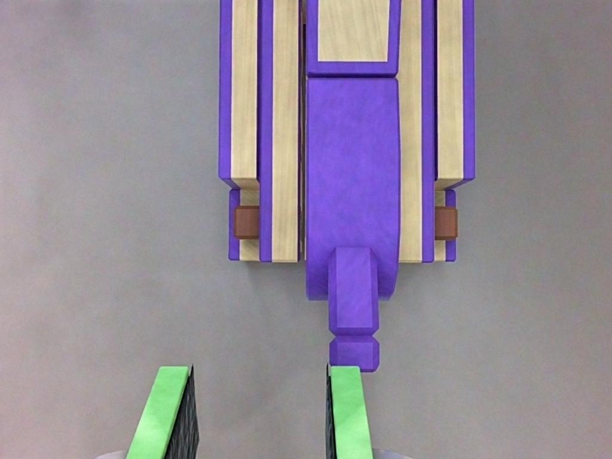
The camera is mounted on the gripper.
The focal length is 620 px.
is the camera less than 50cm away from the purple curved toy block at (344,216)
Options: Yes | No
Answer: Yes
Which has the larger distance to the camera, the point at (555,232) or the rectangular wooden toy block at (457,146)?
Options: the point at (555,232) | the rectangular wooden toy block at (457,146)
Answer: the point at (555,232)
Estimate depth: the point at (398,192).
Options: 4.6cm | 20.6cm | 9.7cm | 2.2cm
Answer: 20.6cm
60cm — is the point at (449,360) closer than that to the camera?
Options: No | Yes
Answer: Yes
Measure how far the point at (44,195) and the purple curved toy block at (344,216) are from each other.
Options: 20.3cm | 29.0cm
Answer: 20.3cm
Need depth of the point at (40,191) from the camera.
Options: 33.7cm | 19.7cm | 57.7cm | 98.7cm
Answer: 33.7cm
